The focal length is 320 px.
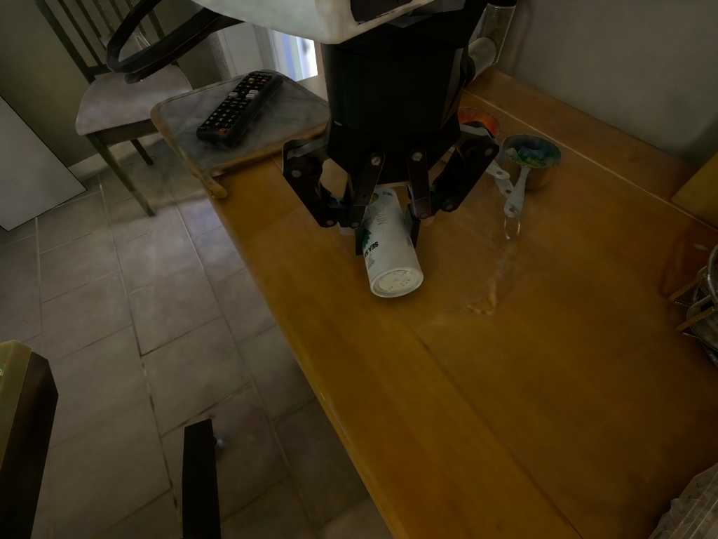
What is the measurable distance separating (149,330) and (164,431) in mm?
394

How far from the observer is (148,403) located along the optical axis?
1.069 m

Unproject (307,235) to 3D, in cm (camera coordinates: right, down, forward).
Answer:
(-5.0, -3.3, 31.1)

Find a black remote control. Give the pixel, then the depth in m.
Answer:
[261,90], 0.417 m

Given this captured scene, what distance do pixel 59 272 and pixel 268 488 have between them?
1319 mm

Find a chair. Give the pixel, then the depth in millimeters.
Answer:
(104, 107), 1241 millimeters

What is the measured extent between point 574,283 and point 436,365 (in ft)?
0.479

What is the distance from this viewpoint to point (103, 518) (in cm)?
89.3

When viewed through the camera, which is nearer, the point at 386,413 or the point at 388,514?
the point at 388,514

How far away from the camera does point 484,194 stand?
34.1 centimetres

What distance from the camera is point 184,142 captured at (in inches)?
15.36

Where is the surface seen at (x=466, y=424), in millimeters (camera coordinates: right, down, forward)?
(71, 102, 211)

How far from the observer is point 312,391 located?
1.070 metres

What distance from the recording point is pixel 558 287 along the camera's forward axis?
271 millimetres

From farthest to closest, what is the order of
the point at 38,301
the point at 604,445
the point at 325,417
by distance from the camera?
the point at 38,301 > the point at 325,417 > the point at 604,445

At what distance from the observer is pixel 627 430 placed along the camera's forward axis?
207 mm

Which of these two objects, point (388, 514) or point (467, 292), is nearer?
point (388, 514)

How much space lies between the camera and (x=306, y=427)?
1008 mm

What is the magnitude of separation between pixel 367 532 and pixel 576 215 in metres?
0.950

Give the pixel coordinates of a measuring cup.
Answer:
(526, 181)
